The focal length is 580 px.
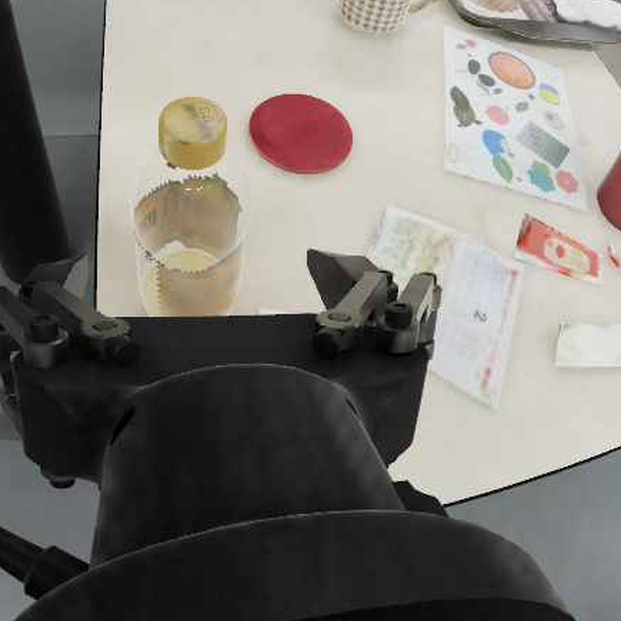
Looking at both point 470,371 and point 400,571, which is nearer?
point 400,571

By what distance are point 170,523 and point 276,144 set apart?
0.42m

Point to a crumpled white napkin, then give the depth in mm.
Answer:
(580,10), 612 mm

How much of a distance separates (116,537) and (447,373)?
351 mm

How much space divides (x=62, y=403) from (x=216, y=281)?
20.2 centimetres

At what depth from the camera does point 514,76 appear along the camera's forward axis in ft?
1.84

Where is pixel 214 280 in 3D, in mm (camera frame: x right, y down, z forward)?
(-50, -16, 301)

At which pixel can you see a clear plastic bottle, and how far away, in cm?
(214, 207), 25.2 cm

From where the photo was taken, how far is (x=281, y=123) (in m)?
0.47

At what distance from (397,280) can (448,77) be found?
24.8 cm

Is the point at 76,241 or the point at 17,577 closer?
the point at 17,577

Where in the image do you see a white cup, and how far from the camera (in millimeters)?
[377,12], 518 millimeters

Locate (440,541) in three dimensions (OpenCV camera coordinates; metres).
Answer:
(0.012, 0.021, 0.049)

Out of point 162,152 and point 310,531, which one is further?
point 162,152

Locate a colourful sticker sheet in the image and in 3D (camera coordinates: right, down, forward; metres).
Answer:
(534, 140), at (0.223, -0.150, 0.521)

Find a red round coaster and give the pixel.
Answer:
(311, 140)

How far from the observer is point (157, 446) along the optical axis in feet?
0.26

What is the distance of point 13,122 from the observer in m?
0.57

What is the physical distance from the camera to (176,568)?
1.75 inches

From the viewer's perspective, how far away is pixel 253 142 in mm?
453

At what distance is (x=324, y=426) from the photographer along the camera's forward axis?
84 millimetres

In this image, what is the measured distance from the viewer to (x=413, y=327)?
12.8cm
